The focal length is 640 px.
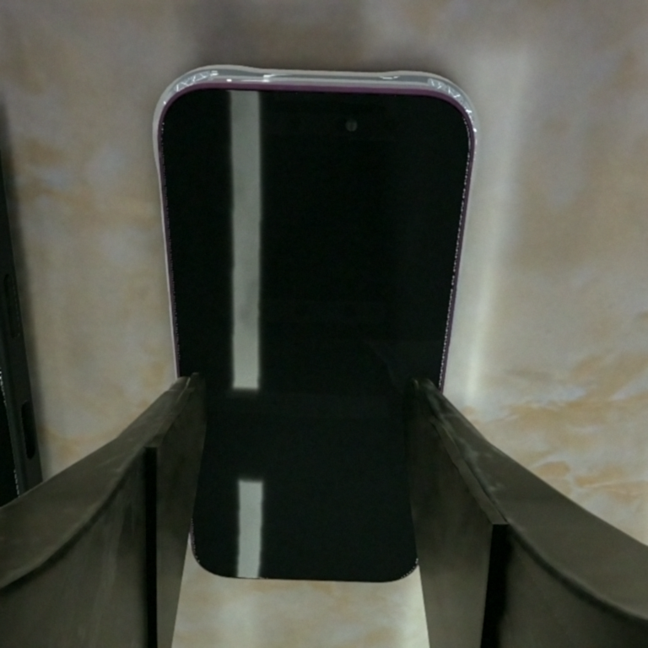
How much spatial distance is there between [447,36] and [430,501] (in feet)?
0.34

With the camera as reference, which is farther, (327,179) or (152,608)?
(327,179)

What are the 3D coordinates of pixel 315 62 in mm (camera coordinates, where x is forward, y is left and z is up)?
(152, 2, 62)

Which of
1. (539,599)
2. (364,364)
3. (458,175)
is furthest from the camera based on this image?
(364,364)

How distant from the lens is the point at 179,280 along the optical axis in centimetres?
15.8

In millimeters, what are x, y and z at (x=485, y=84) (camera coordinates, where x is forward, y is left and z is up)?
(155, -39, 58)

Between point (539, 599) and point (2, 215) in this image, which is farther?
point (2, 215)

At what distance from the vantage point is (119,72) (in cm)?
15.3

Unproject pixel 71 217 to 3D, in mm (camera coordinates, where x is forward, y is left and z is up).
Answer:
(168, 66, 28)

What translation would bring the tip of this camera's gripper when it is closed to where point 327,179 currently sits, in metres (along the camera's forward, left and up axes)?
(0.006, -0.005, 0.043)

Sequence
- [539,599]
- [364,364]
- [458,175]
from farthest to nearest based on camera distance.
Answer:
[364,364], [458,175], [539,599]

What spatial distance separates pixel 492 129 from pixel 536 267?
0.131 ft

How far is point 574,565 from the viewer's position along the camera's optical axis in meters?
0.07

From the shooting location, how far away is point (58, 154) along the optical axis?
16.1 centimetres

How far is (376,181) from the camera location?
14.6 cm

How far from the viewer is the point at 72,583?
73 millimetres

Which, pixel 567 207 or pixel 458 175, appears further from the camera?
pixel 567 207

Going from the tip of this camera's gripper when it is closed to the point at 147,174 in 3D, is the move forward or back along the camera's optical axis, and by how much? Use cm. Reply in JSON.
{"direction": "forward", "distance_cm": 2.4}

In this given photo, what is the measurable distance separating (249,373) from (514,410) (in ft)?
0.27

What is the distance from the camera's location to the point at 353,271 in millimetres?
156

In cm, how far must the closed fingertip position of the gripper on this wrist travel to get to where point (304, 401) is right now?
3.4

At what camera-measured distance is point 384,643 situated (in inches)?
9.49

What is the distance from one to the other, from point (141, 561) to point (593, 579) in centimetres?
6.9

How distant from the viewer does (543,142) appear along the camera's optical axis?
16.1cm

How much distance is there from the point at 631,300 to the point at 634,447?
0.170 feet

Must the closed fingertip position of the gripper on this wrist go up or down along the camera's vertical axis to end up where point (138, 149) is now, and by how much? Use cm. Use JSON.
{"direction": "up", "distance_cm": 5.3}

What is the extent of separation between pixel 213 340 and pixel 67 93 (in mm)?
69
